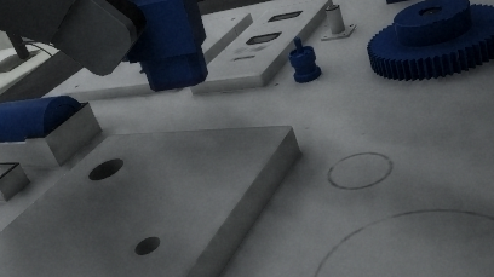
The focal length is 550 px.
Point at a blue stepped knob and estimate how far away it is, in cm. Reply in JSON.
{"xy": [305, 67], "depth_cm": 28.3}
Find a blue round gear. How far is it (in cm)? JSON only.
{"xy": [412, 57], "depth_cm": 24.4}
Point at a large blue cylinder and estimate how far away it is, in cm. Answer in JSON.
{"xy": [23, 117], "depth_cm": 31.2}
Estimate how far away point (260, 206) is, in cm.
19.8
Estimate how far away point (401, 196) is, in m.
0.180
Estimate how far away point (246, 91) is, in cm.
30.5
